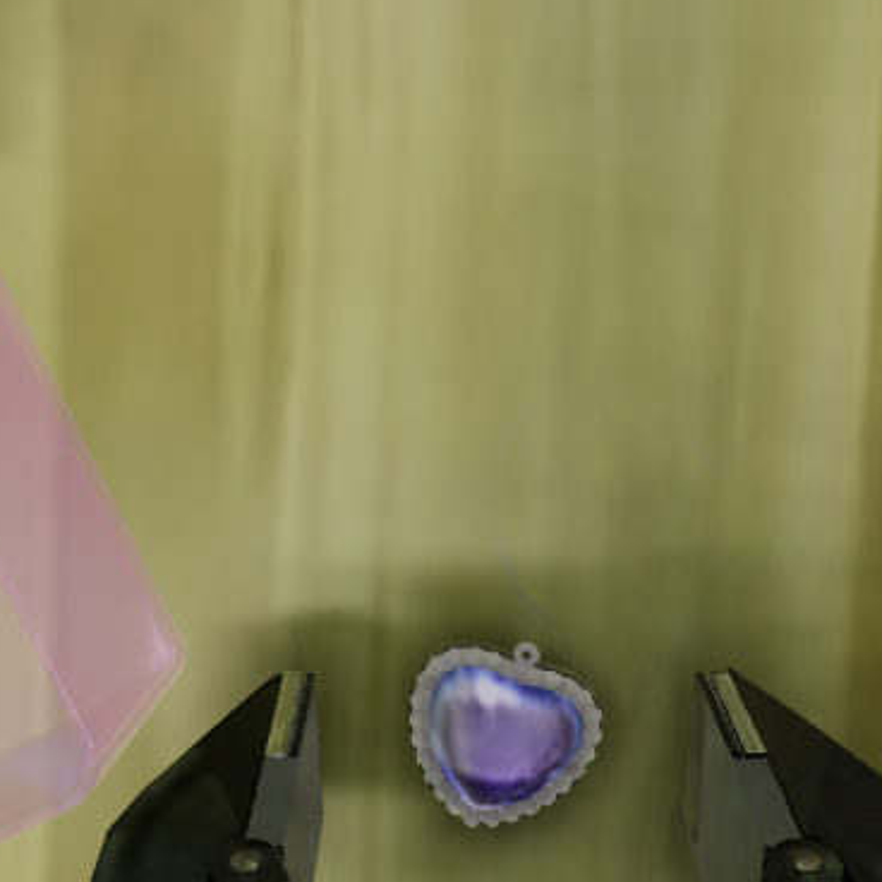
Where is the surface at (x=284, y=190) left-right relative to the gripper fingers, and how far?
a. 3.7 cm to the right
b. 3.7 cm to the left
b
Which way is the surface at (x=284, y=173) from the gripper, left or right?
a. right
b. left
b
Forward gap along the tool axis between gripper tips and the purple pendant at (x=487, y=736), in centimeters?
0.7 cm.
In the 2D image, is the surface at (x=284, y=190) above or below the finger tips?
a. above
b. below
a
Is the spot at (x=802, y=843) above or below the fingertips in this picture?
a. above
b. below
b
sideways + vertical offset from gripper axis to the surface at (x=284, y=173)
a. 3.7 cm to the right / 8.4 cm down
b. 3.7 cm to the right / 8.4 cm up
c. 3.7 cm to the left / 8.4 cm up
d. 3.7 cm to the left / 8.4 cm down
c
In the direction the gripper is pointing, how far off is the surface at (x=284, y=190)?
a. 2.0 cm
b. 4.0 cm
b
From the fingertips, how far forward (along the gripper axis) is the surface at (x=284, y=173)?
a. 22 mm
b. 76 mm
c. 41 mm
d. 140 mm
c
